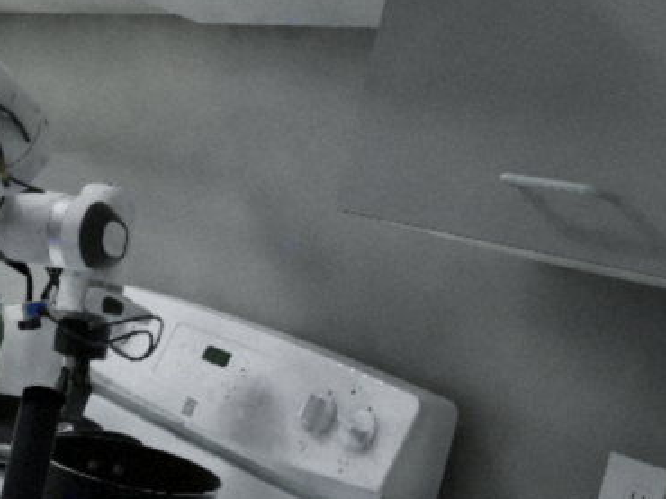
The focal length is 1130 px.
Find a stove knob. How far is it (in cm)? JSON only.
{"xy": [321, 411], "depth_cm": 143.5}
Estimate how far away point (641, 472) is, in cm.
121.9
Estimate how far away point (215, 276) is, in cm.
183.8
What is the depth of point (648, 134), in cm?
91.2
